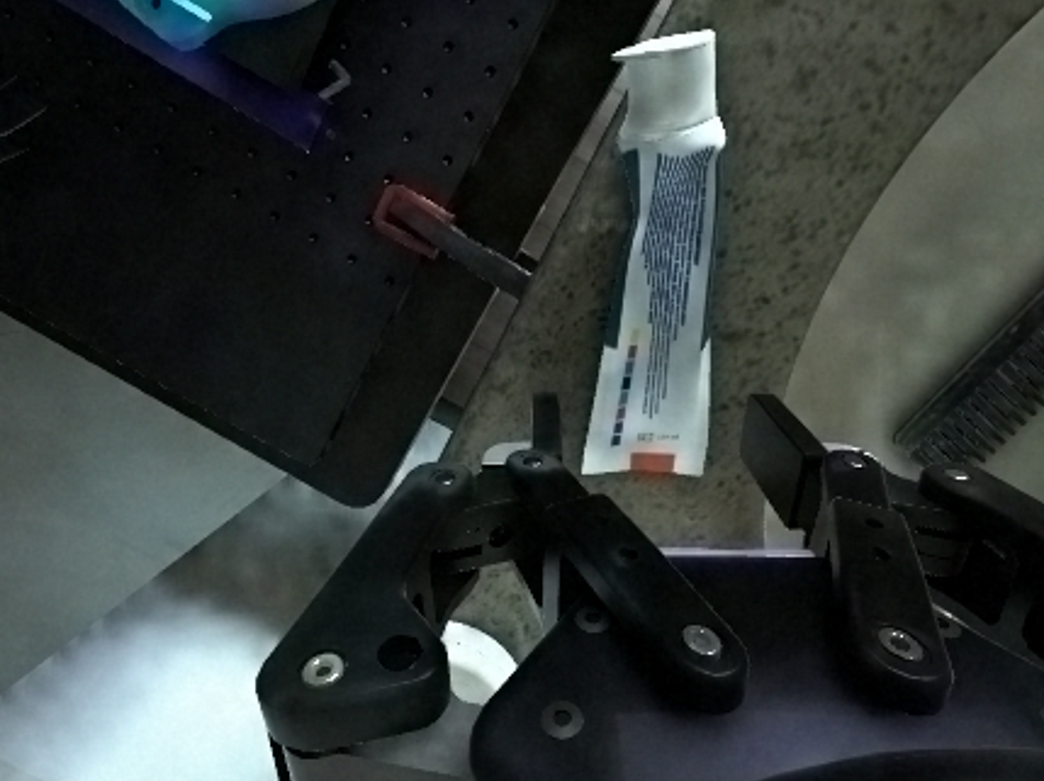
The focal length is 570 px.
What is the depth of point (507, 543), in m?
0.12
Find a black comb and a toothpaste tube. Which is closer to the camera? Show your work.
Black comb: at (1040, 310), depth: about 33.5 cm
Toothpaste tube: at (633, 390), depth: about 22.6 cm
Compare the depths: 22.6 < 33.5
Closer: toothpaste tube
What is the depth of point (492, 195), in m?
0.33
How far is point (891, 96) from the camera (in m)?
0.20
